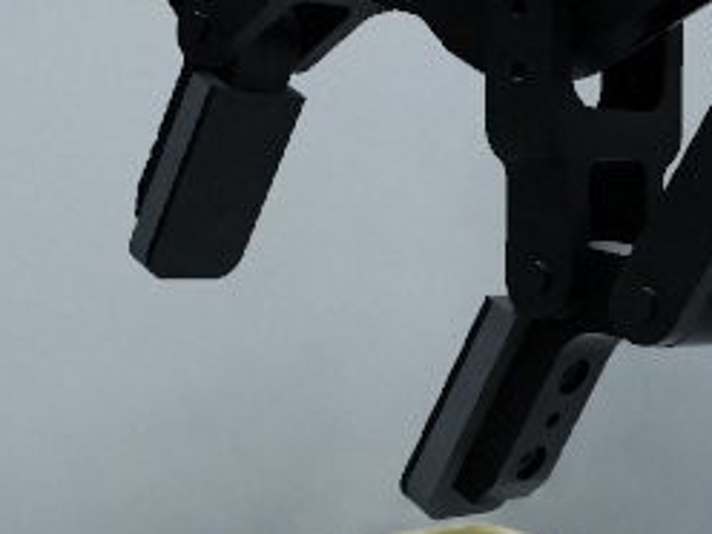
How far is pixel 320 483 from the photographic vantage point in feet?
1.673

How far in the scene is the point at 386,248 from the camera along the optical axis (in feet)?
1.967

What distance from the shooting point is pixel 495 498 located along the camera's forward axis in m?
0.305

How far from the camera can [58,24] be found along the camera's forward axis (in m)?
0.725

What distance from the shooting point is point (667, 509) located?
498 mm

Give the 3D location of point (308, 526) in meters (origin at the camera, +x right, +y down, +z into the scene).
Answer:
(-0.012, 0.066, 0.496)

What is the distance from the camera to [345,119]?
0.664 m

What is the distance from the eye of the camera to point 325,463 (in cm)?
51.6

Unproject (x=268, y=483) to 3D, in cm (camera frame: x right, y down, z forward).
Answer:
(-2.3, 5.6, 51.0)

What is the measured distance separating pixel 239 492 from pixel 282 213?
0.132 meters

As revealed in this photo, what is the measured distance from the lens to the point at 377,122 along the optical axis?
0.662 m

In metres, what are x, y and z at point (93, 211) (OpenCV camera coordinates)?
(-0.082, -0.017, 0.621)

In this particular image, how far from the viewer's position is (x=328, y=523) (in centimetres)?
49.7
